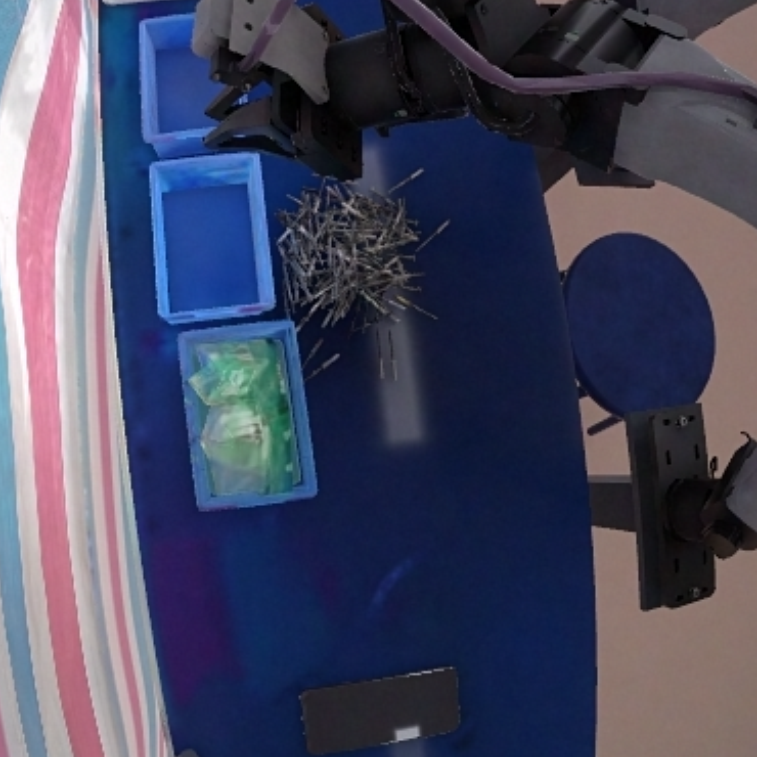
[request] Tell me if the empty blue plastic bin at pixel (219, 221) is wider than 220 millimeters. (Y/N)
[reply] N
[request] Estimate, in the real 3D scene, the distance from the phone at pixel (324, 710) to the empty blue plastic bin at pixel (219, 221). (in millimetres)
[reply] about 462 millimeters
